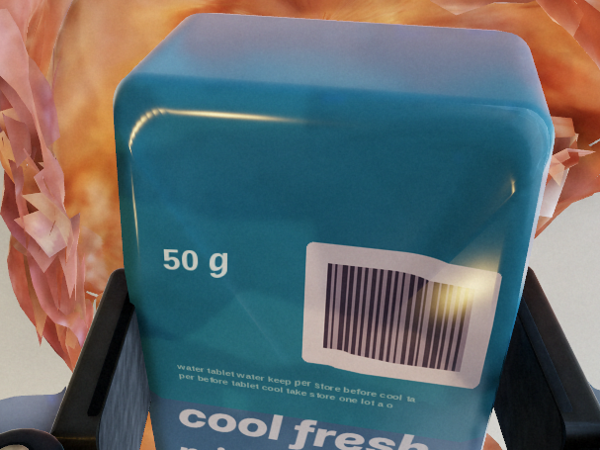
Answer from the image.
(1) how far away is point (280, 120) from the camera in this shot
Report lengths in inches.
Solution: 3.5
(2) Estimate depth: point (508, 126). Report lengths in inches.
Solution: 3.3
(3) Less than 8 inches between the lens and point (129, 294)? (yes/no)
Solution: yes
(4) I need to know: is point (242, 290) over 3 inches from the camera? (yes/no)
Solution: yes
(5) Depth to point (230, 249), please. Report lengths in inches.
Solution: 3.9
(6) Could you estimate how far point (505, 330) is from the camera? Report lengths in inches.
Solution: 3.8
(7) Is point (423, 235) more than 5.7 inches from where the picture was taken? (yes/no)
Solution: no
